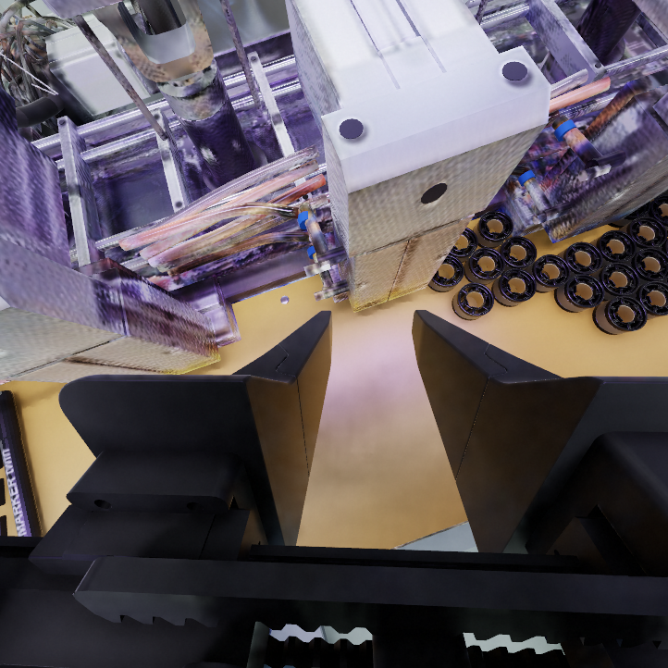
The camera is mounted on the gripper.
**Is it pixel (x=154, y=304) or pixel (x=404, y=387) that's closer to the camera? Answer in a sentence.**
Pixel (x=154, y=304) is the nearer one.

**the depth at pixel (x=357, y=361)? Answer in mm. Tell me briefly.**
Around 221 mm.

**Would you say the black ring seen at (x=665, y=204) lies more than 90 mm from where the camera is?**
Yes

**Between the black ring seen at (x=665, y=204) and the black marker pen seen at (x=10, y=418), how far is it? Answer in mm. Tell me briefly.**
~523 mm

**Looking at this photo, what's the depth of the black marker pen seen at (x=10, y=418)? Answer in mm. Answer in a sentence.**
That's 219 mm.

